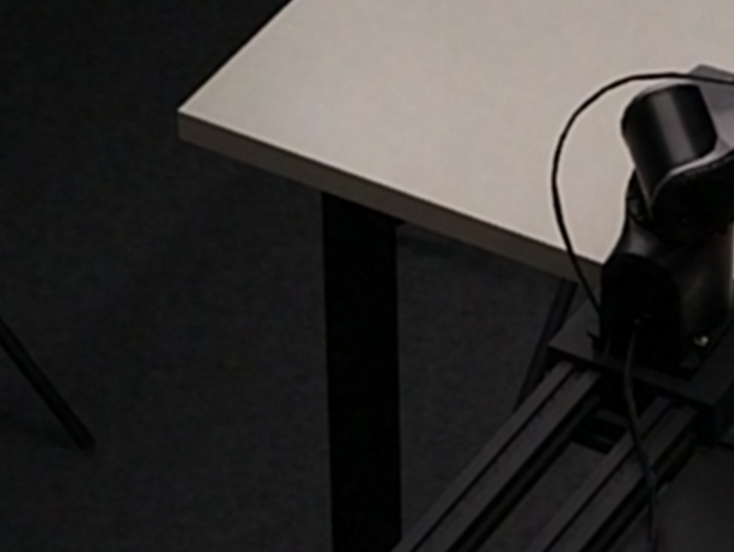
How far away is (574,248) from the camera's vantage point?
11.477 ft

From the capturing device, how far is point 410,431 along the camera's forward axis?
4.507 m

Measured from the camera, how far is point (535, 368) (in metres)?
4.407

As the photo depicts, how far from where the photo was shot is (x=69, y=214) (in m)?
4.752

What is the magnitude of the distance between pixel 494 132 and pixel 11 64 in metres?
1.402

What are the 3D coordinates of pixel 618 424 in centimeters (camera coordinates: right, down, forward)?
(16.4, 9.7, 339.2)

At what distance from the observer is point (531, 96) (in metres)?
3.631

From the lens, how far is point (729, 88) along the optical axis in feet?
10.831

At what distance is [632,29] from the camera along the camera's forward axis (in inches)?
145.29

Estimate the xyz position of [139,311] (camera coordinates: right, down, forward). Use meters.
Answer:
(-0.203, 0.032, 4.641)

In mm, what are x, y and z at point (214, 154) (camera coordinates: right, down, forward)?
(-141, -112, 4818)

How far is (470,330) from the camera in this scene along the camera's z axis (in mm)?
4612

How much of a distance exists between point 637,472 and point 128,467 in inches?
48.35

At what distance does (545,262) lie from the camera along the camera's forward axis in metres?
3.515
